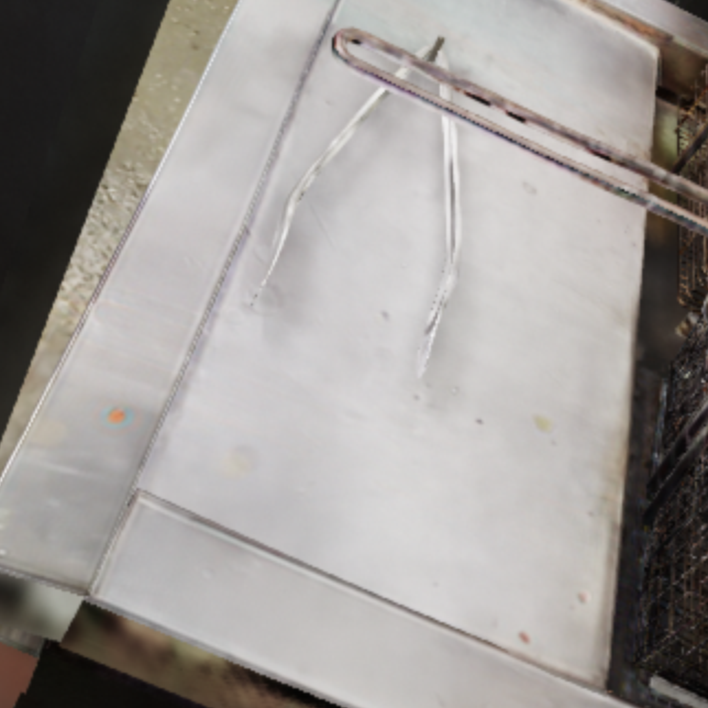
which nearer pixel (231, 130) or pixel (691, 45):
Pixel (231, 130).
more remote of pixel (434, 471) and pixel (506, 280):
Pixel (506, 280).
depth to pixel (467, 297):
78.5 cm.
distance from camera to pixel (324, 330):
73.0 cm.
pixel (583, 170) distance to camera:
62.4 cm.
